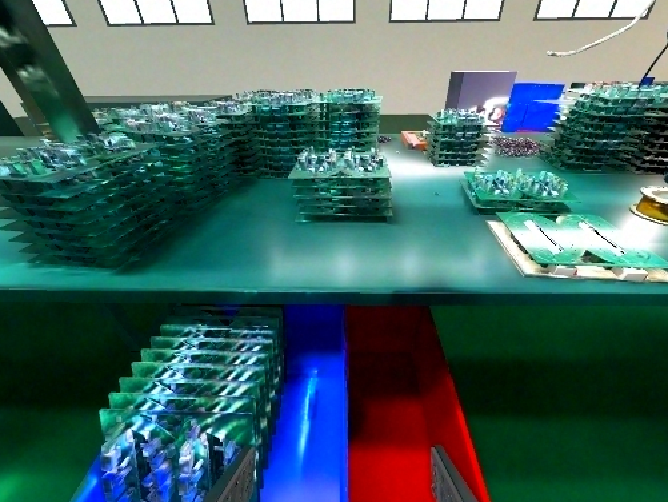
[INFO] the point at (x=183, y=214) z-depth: 54.9 cm
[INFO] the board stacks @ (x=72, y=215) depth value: 38.6 cm
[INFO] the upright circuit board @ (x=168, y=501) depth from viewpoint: 31.9 cm
